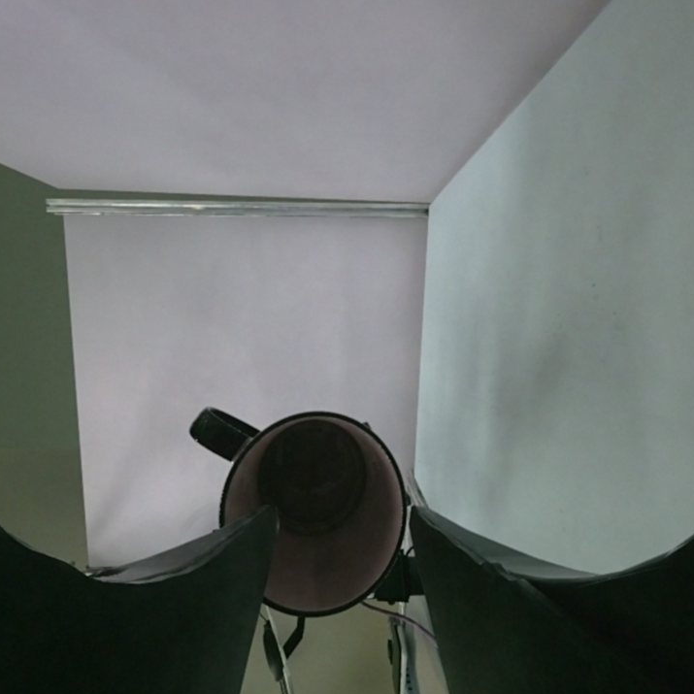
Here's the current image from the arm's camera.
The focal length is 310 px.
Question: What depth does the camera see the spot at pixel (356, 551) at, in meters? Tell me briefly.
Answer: Measured from the camera, the spot at pixel (356, 551) is 0.176 meters away.

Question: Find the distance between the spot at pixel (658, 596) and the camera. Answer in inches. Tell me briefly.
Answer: Relative to the camera, the spot at pixel (658, 596) sits at a depth of 1.2 inches.

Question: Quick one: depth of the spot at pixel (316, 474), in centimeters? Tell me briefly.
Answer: The camera is separated from the spot at pixel (316, 474) by 22.4 centimeters.

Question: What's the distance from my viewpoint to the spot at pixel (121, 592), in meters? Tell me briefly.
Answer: In this image, the depth of the spot at pixel (121, 592) is roughly 0.040 meters.

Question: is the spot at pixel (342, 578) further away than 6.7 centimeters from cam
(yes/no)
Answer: Yes.

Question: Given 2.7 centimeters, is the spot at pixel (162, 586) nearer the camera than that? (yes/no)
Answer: No.

